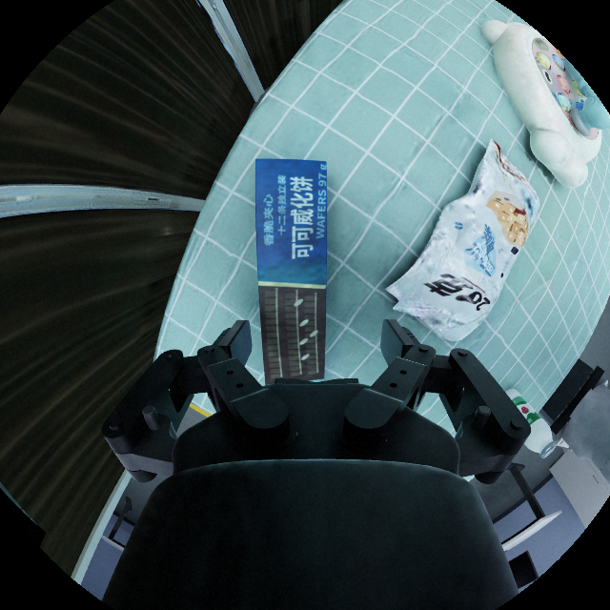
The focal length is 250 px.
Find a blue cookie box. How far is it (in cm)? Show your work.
Position in the image: (296, 250)
Opposite edges: (257, 271), (326, 271)
Size in the image = 326 - 257 = 69 px
Actual size ≈ 4.8 cm
Depth = focal length · actual size / size in the image = 250 · 4.8 / 69 = 17.4 cm
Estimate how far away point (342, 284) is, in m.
0.22
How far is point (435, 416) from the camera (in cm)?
26.2
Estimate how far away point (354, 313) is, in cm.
22.4
